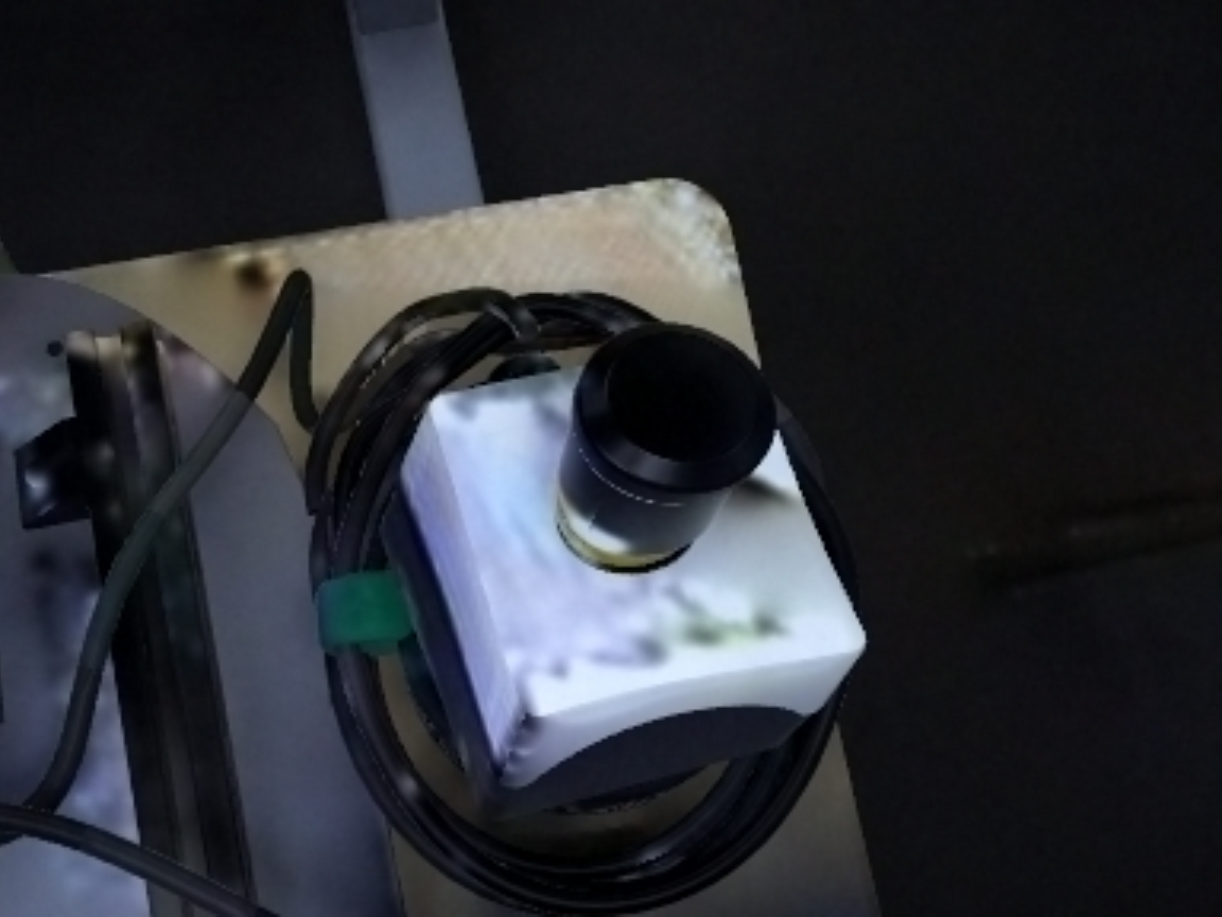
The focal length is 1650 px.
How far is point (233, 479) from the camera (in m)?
0.422
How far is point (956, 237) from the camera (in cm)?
128.7
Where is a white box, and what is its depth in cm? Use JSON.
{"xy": [638, 488], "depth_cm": 29.1}
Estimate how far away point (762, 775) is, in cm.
39.0
